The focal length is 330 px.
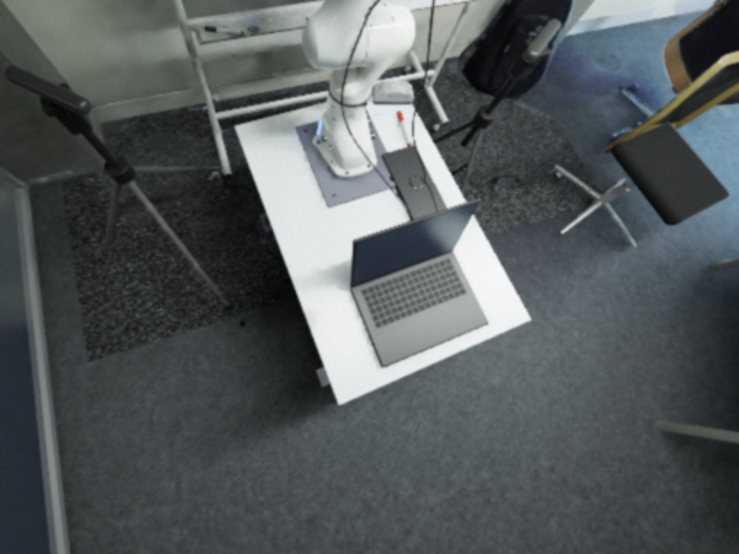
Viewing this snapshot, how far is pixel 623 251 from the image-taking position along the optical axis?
212.3cm

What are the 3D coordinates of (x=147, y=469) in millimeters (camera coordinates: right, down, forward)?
(-924, 785, 1305)

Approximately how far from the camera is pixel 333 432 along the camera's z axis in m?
1.510

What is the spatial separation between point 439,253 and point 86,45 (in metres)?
1.713

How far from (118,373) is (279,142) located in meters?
1.225

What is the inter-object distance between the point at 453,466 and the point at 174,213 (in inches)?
70.50

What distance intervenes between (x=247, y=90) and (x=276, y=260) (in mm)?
1041

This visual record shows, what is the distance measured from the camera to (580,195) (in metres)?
2.167

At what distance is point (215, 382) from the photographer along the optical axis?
1.443 metres

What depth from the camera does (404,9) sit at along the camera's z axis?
27.67 inches

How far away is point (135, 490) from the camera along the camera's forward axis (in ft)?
4.196

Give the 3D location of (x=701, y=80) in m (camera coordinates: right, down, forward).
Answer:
(1.222, -0.745, 1.382)

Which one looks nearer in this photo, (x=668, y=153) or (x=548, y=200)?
(x=668, y=153)

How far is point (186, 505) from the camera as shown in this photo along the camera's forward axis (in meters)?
1.311

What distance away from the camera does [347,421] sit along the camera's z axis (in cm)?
153.7

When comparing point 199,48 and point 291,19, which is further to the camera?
point 199,48

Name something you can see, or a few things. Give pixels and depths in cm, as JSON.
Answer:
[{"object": "laptop", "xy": [405, 264], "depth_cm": 95.4}, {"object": "chair", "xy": [656, 144], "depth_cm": 170.6}]
